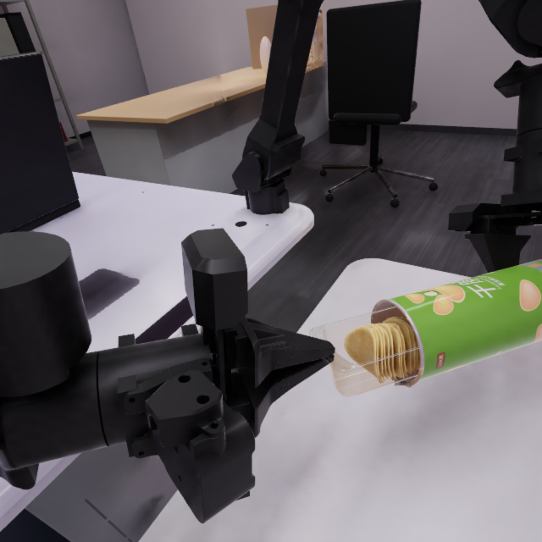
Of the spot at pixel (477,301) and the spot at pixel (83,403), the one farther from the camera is the spot at pixel (477,301).
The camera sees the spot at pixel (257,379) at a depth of 23cm.
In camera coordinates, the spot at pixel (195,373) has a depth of 19cm.
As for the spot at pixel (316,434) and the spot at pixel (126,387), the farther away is the spot at pixel (316,434).
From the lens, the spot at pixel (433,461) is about 36cm away.
